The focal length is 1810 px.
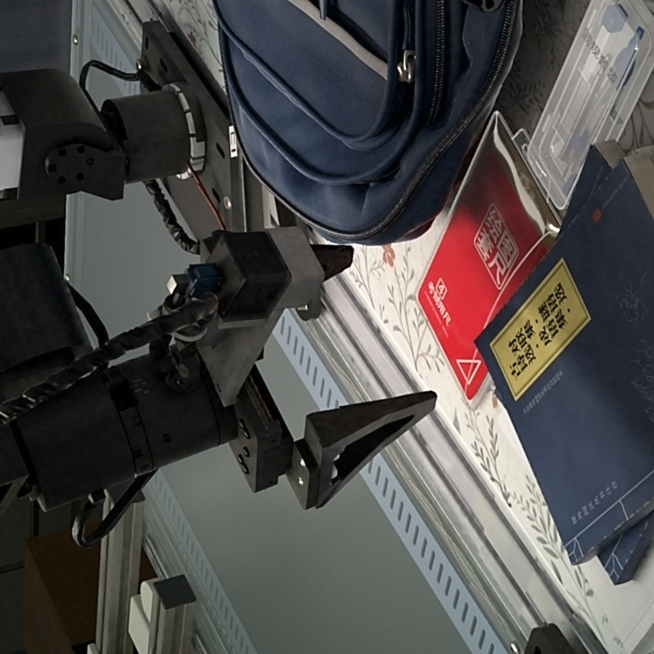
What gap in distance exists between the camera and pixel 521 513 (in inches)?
39.58

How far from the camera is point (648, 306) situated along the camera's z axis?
0.781m

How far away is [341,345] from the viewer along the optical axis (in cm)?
119.8

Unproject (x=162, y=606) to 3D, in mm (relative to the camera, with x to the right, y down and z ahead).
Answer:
(-144, 245, 1585)

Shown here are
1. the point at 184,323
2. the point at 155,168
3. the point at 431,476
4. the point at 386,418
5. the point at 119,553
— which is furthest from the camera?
the point at 119,553

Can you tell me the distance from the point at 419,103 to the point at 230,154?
310 mm

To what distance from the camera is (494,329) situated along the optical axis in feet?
2.983

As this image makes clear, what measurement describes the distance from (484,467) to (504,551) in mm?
51

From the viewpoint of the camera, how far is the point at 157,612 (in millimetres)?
1612

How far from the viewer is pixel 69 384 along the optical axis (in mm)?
776

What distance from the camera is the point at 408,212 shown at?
95.7cm

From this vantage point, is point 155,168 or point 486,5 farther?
point 155,168

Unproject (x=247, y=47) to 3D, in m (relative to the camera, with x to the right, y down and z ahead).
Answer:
(-0.047, -0.165, 1.066)

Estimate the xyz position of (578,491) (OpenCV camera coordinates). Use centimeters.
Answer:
(12.1, 7.9, 86.8)

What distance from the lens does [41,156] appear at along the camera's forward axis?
123.4cm

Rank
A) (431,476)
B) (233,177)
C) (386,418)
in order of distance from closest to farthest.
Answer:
1. (386,418)
2. (431,476)
3. (233,177)

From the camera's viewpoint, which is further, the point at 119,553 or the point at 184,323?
the point at 119,553

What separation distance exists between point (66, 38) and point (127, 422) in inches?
31.67

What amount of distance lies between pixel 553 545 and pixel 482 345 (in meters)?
0.130

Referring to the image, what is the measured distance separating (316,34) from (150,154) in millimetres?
322

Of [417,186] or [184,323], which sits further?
[417,186]

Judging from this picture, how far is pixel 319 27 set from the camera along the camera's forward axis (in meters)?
0.981

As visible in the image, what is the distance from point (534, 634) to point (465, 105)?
0.294 metres
